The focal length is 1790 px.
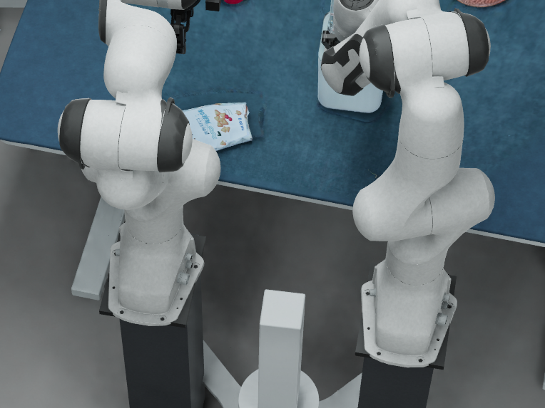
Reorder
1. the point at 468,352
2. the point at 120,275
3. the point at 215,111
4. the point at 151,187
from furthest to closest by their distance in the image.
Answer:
1. the point at 468,352
2. the point at 215,111
3. the point at 120,275
4. the point at 151,187

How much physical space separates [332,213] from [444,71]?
4.923 ft

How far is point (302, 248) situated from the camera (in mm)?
4401

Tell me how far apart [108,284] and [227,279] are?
883 millimetres

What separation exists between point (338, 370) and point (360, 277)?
0.262 meters

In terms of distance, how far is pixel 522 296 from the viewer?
4338mm

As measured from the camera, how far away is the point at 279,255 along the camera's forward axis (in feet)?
14.403

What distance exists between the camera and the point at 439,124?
297.3 centimetres

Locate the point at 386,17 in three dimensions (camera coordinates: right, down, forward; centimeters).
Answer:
(19.4, -31.9, 307.0)

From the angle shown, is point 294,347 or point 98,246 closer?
point 294,347

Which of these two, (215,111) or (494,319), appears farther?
(494,319)

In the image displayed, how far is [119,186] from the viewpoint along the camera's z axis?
2958 mm

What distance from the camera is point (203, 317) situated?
4293 millimetres

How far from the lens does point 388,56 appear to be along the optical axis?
2.960m

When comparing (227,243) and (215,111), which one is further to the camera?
(227,243)

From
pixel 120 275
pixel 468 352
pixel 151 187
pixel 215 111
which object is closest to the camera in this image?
pixel 151 187

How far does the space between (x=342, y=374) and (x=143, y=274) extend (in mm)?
940

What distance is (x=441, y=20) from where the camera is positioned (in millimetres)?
2990

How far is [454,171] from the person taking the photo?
3.086 meters

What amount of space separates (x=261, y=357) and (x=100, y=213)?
995 mm

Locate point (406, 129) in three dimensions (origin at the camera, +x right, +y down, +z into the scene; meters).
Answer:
(0.225, -0.126, 3.011)

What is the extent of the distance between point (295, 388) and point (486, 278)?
35.10 inches

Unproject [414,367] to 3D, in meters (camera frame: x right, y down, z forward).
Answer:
(0.284, 0.328, 3.585)
